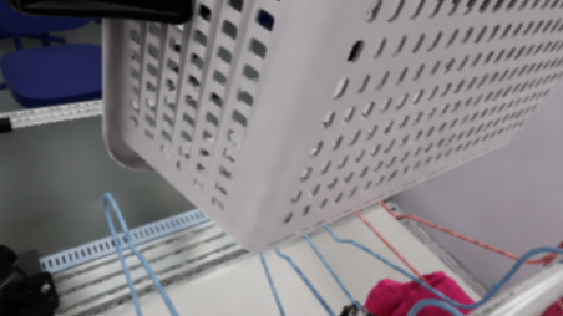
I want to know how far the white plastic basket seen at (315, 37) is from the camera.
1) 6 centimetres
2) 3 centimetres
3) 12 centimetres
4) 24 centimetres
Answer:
3
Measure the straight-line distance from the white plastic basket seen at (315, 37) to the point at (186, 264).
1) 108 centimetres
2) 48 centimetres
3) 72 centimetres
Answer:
3
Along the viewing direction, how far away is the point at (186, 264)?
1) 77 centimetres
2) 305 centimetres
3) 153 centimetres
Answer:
1
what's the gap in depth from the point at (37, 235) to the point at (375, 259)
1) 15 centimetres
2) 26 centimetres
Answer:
1
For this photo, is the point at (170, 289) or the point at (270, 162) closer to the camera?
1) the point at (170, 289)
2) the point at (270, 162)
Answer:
2
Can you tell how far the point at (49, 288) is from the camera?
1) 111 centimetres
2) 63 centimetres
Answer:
2
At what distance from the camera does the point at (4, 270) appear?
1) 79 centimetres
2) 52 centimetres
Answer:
2
